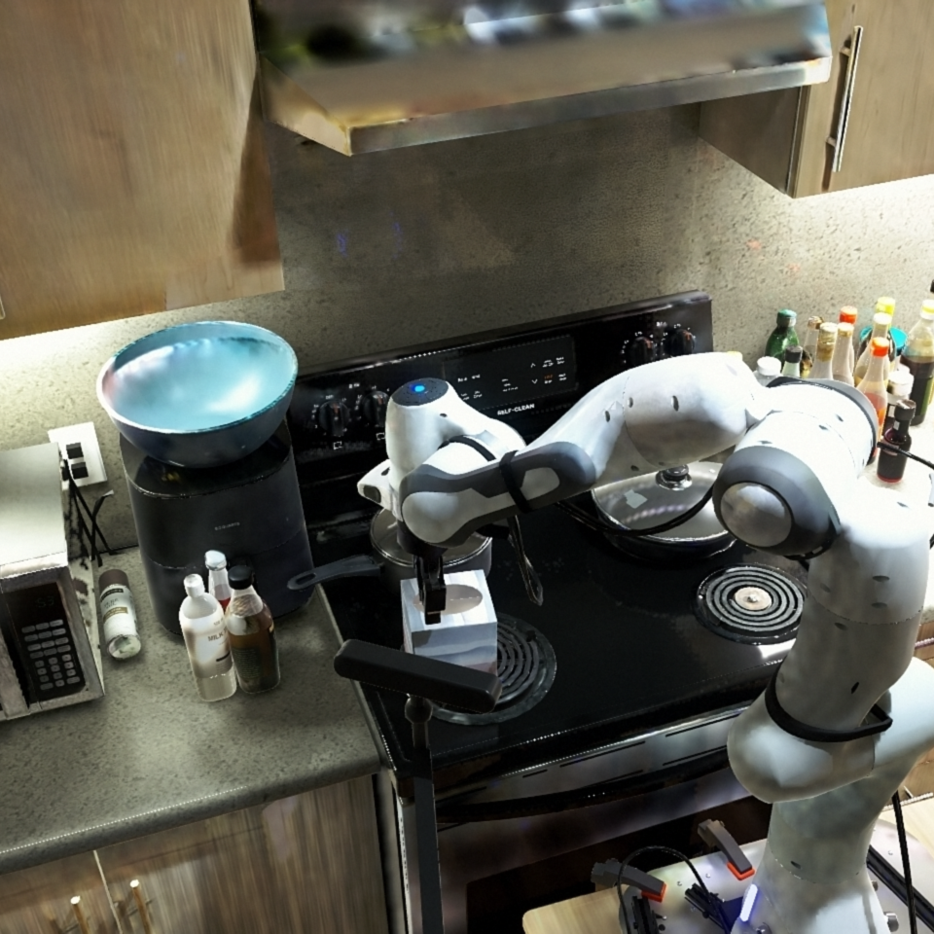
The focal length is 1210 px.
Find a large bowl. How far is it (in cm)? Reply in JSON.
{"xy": [212, 395], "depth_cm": 190.7}
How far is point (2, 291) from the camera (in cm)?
149.6
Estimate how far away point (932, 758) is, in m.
2.209
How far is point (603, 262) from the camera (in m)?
2.094
